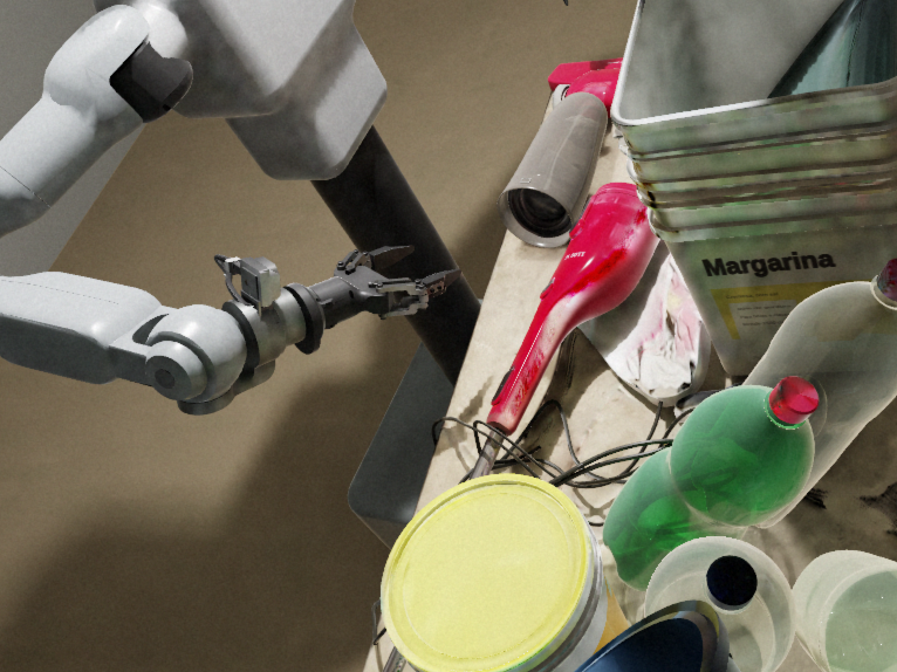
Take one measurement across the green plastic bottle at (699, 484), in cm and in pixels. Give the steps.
Real span ≈ 9.4 cm
Edges: (664, 449), (745, 530)
Span in pixels = sqrt((745 - 664)^2 + (530 - 449)^2) = 115 px
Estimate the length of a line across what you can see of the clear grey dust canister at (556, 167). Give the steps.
Real span ≈ 9.5 cm
Edges: (525, 154), (592, 182)
Span in pixels = sqrt((592 - 525)^2 + (182 - 154)^2) = 73 px
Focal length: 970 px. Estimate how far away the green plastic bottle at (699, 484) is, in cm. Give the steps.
Depth = focal length * real span / span in pixels = 970 * 9.4 / 115 = 79.3 cm
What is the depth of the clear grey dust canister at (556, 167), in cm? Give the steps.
Depth = focal length * real span / span in pixels = 970 * 9.5 / 73 = 126.2 cm
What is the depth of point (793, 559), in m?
0.91
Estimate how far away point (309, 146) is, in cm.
135.2
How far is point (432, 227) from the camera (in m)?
1.63
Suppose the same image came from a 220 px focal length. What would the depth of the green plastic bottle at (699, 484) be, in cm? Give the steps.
Depth = focal length * real span / span in pixels = 220 * 9.4 / 115 = 18.0 cm
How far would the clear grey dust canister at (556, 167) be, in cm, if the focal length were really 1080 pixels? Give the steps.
Depth = focal length * real span / span in pixels = 1080 * 9.5 / 73 = 140.5 cm
